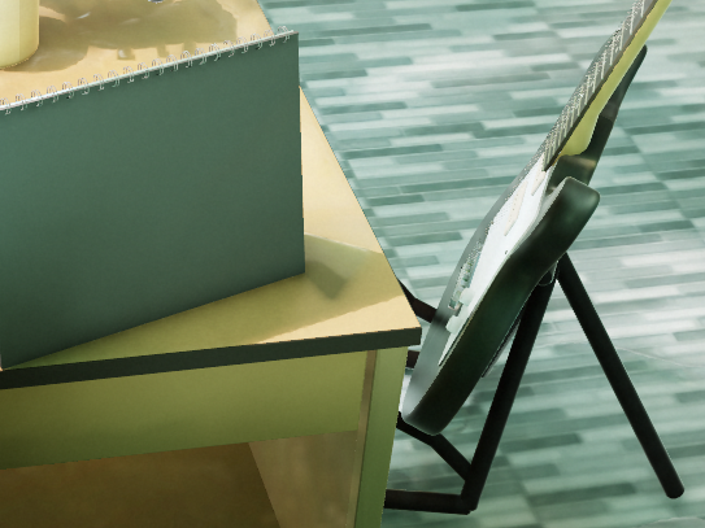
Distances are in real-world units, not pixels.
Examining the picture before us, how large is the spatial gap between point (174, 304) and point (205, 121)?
5.48 inches

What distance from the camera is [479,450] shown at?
2437 mm

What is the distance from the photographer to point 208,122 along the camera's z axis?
65.12 inches

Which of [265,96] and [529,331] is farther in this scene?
[529,331]

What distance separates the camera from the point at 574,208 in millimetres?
2206

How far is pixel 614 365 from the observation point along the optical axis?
2.455m

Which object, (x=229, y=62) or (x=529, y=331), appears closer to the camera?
(x=229, y=62)

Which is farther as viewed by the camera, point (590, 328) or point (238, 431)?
point (590, 328)

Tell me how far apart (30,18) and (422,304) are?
0.762 meters

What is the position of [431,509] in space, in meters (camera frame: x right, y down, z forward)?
(0.083, 0.257, 2.453)

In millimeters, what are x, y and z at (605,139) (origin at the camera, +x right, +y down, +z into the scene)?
(252, -124, 2333)

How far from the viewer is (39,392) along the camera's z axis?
5.493 ft

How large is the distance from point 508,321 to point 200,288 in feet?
2.178

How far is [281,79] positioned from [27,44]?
0.363 m

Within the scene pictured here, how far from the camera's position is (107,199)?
162.8cm

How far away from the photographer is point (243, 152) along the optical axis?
5.516 ft

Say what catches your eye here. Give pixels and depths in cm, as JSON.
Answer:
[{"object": "black floor stand", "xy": [499, 409], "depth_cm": 242.5}, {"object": "desk calendar", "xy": [177, 140], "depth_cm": 164.4}]

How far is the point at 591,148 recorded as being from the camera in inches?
91.44
